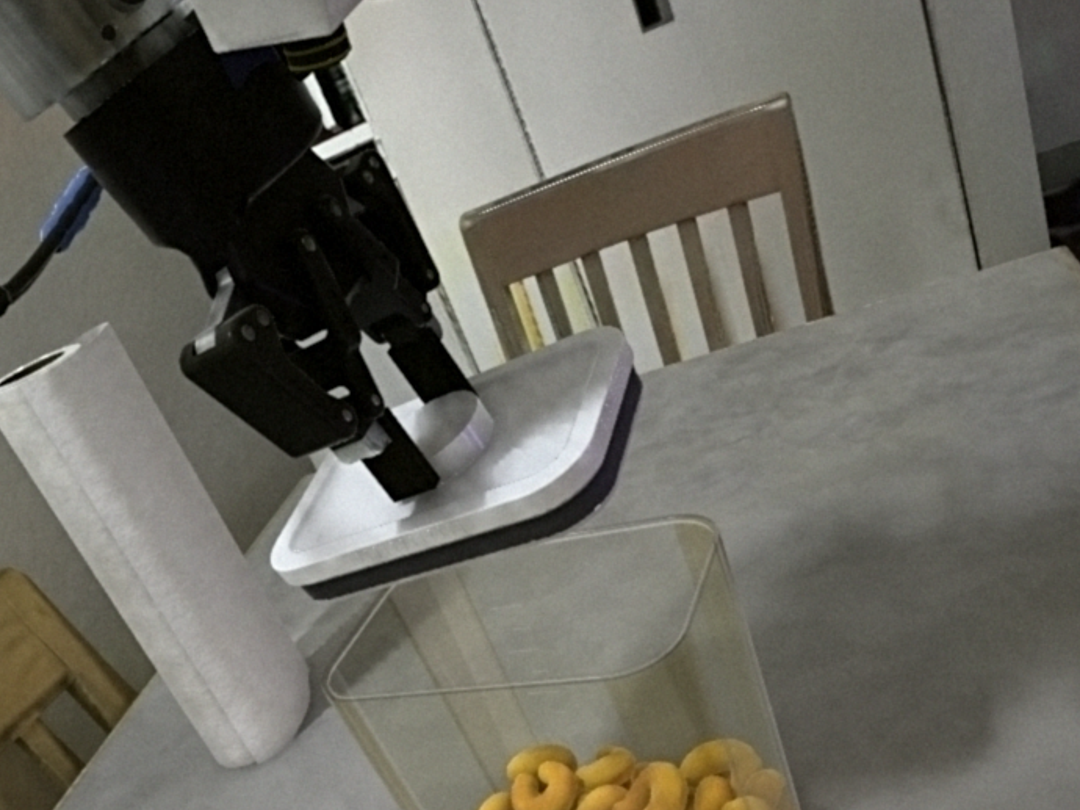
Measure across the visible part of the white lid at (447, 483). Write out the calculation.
Physical span ≈ 16.5 cm
Endpoints: (271, 556), (641, 405)
Apparent span = √((641 - 271)² + (556 - 405)²) = 400 px
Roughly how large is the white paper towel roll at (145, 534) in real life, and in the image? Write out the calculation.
Physical span ≈ 28.3 cm
Endpoints: (43, 357), (272, 754)
Apparent span = √((272 - 43)² + (754 - 357)²) = 458 px
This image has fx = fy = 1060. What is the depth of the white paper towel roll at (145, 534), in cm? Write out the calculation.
Distance = focal length · physical span / apparent span = 1060 · 28.3 / 458 = 65.5 cm
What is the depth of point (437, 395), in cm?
44.6
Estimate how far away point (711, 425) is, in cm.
85.9
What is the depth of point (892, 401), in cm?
76.8
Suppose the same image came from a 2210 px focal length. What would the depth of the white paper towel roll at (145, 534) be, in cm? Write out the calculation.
Distance = focal length · physical span / apparent span = 2210 · 28.3 / 458 = 136.6 cm
